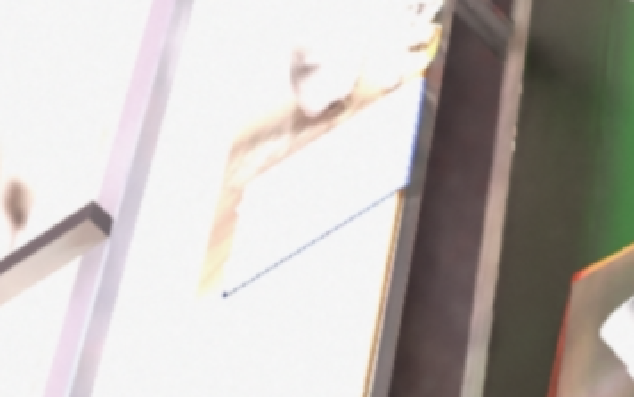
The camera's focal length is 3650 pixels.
The range from the camera to the surface at x=620, y=321 is 12.4 feet.
The surface at x=260, y=193 is at a depth of 15.1 feet.
From the lens, the surface at x=278, y=264 is about 14.6 feet away.
Taking depth into account, the surface at x=536, y=262 and the surface at x=620, y=321 are 4.2 feet apart.
The distance between the lens and the surface at x=250, y=223 is 14.9 feet.
The z-distance from the camera to the surface at x=353, y=81 is 15.3 feet.
